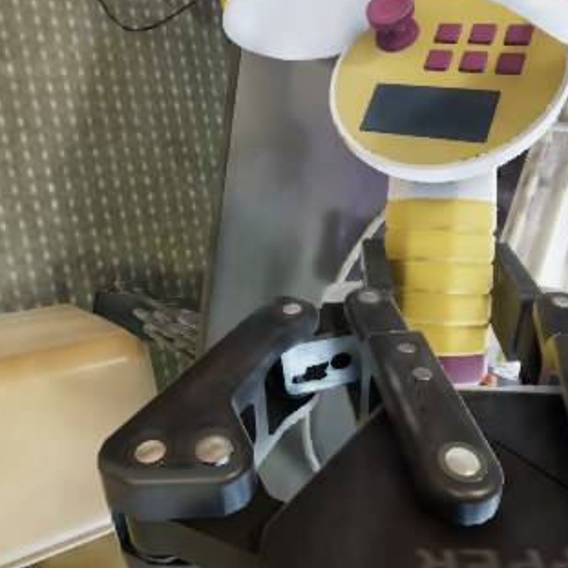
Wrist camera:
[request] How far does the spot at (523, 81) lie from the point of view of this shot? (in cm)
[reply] around 13.1cm
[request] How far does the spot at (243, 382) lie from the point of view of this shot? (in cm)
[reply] around 10.2cm
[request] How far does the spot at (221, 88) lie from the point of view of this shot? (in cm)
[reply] around 97.4cm
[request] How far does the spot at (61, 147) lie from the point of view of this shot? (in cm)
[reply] around 87.5cm
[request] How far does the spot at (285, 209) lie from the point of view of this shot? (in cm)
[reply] around 28.4cm
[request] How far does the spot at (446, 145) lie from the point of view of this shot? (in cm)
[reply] around 13.3cm
